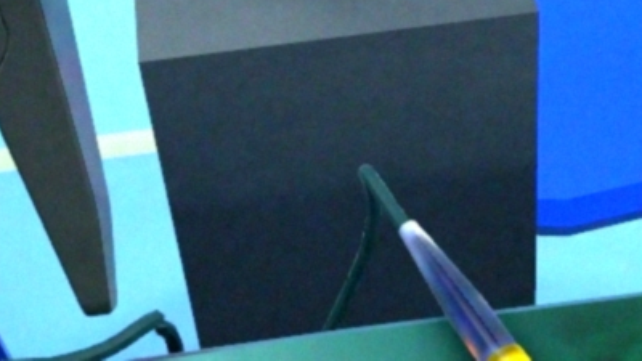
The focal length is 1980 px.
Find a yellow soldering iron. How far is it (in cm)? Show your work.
Location: (491, 347)
Opposite edges: (443, 310), (473, 287)
Span in the image = √((473 − 443)² + (310 − 287)²) = 38 px
True span ≈ 1.2 cm
Distance from the camera = focal length × true span / span in the image = 1980 × 1.2 / 38 = 62.5 cm
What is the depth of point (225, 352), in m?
0.598
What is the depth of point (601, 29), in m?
1.084
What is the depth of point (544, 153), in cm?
102.8
